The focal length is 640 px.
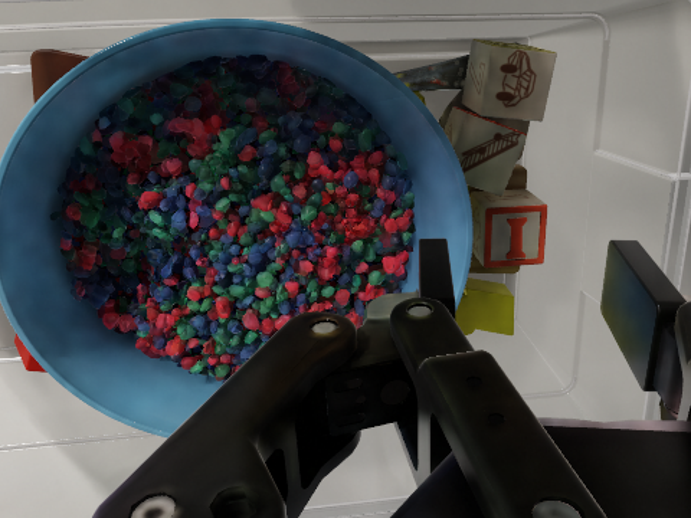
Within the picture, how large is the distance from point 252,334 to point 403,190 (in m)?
0.090

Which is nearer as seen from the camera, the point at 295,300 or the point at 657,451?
the point at 657,451

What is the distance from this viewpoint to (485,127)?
0.276m

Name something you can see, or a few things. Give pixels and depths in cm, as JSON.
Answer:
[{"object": "letter block", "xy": [507, 89], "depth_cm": 27.1}]

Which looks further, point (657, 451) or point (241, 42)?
point (241, 42)

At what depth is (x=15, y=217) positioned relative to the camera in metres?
0.232

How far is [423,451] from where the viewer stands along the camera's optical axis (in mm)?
106

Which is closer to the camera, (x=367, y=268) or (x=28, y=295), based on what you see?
(x=28, y=295)

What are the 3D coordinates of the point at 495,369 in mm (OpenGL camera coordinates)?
(23, -17, -96)

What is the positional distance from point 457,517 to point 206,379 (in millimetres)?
231

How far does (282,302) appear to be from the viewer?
27.1 cm

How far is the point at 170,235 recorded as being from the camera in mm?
263

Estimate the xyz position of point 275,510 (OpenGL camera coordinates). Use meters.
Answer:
(-0.009, -0.031, -0.079)

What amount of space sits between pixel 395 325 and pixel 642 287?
57mm

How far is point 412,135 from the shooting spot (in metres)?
0.248

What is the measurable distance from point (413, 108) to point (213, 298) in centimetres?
11.9

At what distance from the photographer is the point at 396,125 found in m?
0.252

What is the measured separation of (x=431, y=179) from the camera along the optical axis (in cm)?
25.8
